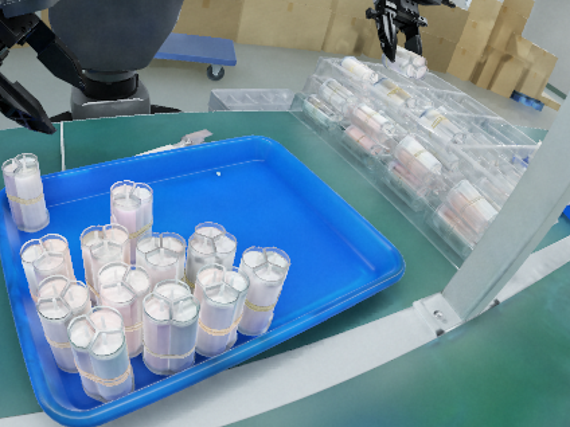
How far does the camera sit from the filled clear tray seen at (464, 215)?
425 millimeters
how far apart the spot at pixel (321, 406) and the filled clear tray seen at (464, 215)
275 millimeters
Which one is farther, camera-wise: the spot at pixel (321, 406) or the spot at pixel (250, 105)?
The spot at pixel (250, 105)
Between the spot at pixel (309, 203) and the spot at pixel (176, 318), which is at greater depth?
The spot at pixel (309, 203)
